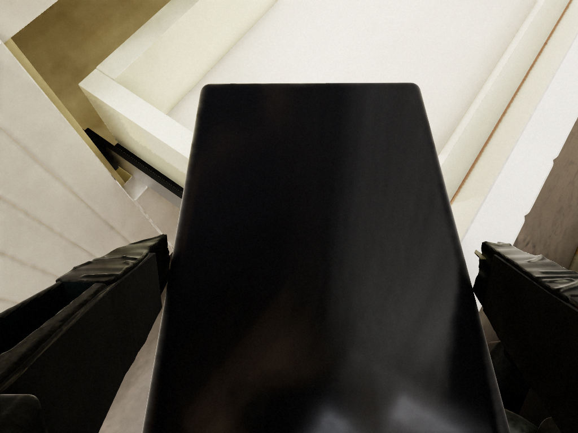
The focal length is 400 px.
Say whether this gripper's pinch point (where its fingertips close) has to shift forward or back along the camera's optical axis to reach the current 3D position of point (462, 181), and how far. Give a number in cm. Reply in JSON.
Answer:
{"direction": "forward", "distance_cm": 10.3}

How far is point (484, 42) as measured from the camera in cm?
31.9

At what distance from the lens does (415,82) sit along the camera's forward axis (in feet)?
0.99

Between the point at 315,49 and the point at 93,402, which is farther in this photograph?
the point at 315,49

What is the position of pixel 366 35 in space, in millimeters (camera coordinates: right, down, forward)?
(60, -142, 315)

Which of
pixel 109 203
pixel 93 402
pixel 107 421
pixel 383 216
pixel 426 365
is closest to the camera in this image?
pixel 93 402

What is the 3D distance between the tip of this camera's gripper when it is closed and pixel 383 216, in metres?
0.02

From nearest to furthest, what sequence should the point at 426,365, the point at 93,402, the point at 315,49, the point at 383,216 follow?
the point at 93,402, the point at 426,365, the point at 383,216, the point at 315,49

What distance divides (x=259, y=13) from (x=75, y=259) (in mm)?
229

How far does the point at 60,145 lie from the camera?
0.21 metres

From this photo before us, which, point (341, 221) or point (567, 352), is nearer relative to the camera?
point (567, 352)

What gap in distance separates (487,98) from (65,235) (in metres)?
0.27

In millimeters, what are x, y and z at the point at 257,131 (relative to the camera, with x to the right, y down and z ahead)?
(-10, -26, 124)

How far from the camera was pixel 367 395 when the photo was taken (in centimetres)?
8.4

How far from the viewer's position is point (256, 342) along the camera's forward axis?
9.0 centimetres

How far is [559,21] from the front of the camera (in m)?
0.25

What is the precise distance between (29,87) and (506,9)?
35.1 cm

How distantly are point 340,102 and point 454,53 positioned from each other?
23.2 cm

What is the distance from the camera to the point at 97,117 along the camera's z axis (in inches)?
12.68

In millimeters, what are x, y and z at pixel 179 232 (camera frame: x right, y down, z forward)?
(-29, 4, 106)

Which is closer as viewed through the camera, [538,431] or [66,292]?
[66,292]

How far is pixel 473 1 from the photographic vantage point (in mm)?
333

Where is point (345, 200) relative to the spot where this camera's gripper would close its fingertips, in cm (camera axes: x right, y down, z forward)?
(0.8, -1.6, 0.5)

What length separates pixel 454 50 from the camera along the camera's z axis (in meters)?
0.31

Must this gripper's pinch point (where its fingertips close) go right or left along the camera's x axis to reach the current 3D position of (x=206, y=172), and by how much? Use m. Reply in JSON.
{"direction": "left", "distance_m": 0.031}

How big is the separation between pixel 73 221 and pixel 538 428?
1.198ft

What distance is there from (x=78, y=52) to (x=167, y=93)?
0.14 meters
